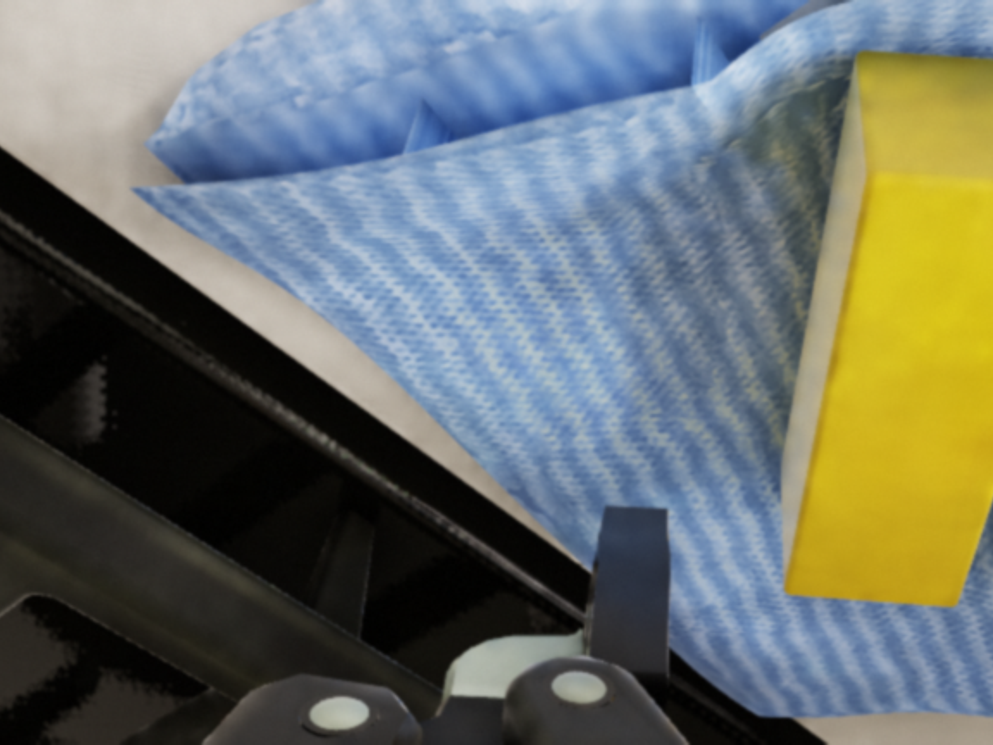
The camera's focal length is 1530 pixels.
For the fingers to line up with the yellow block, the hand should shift 0.004 m right.
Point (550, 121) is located 0.072 m from the end effector's fingertips.
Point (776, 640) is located 0.113 m from the end effector's fingertips.
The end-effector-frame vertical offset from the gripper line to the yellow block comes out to 0.034 m up.
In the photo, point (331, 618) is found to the left of the gripper.
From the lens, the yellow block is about 0.183 m away.
